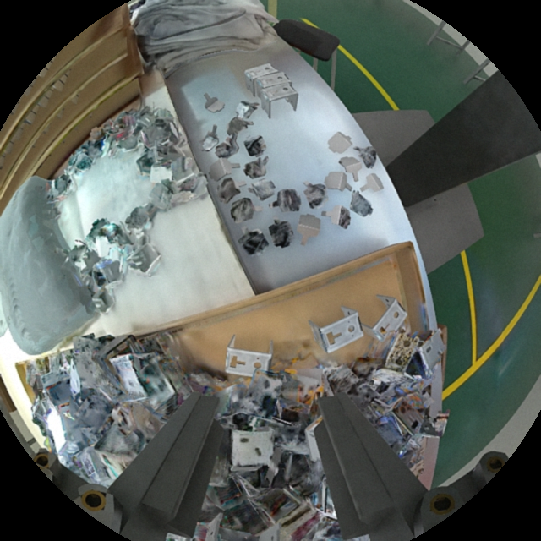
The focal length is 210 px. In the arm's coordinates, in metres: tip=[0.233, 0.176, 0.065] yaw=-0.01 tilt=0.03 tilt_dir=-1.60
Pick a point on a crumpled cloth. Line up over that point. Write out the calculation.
Crumpled cloth: at (199, 46)
Where the gripper would land: (269, 355)
Offset right in the picture ≈ -0.108 m
Offset up in the picture ≈ 0.398 m
Picture right, in the arm's axes = (cos(yaw), sin(yaw)) = (cos(-0.01), sin(-0.01)) = (1.000, -0.010)
Picture up, in the arm's axes = (-sin(yaw), cos(yaw)) = (0.010, 1.000)
Move = offset right * picture right + offset up * picture up = -0.108 * (1.000, -0.010) + 0.398 * (0.010, 1.000) = (-0.104, 0.399) m
New position = tip + move = (0.233, 0.176) + (-0.104, 0.399) = (0.129, 0.575) m
Length of the move = sqrt((-0.104)^2 + 0.399^2) = 0.412 m
Lined up before moving (within 0.02 m)? 0.412 >= 0.02, so no
